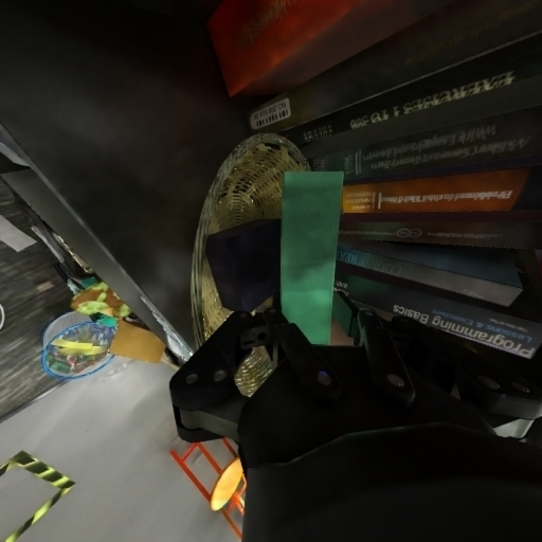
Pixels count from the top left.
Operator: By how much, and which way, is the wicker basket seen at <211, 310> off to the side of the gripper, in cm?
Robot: Left by 9.2 centimeters
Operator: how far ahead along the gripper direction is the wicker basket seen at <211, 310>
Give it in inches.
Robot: Approx. 0.4 inches
